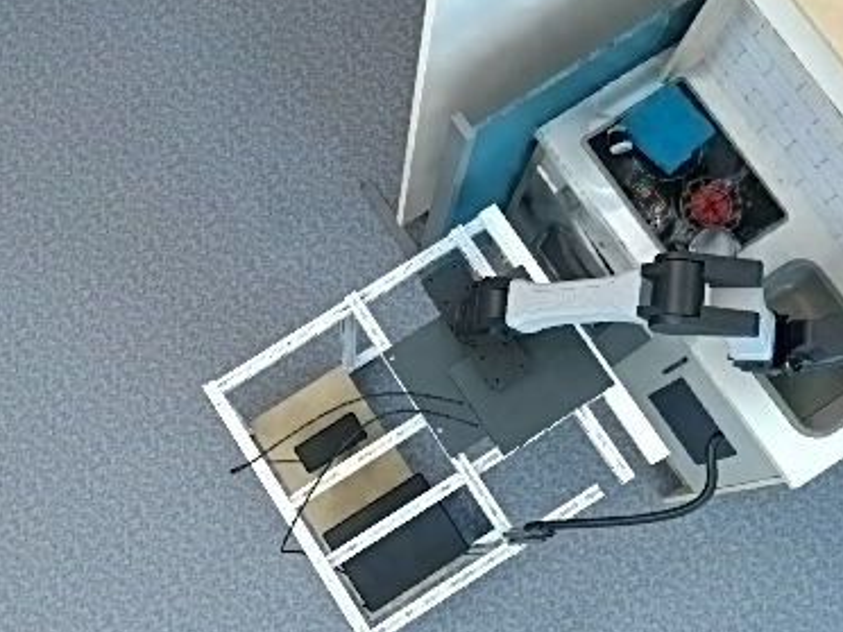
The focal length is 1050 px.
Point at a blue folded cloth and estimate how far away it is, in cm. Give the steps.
Pixel: (656, 130)
Edges: (643, 101), (690, 155)
Size in pixels = sqrt((690 - 643)^2 + (155 - 101)^2) = 72 px
Real size ≈ 11.0 cm
Distance from the camera = focal length * real size / size in pixels = 1050 * 11.0 / 72 = 160.4 cm
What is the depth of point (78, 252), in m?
2.295
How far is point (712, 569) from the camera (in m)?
2.125
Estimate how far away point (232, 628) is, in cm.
214.5
